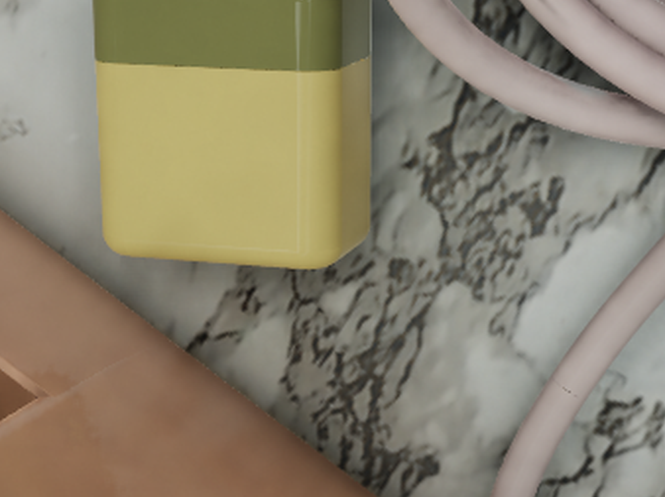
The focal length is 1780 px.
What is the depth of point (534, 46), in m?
0.290
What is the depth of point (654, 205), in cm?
29.3
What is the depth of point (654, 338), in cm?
30.0
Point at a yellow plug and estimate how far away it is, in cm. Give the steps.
Pixel: (197, 61)
Endpoints: (98, 117), (369, 117)
Span in the image = 369 - 98 = 271 px
Real span ≈ 4.4 cm
Distance from the camera = focal length · real span / span in the image = 1780 · 4.4 / 271 = 28.9 cm
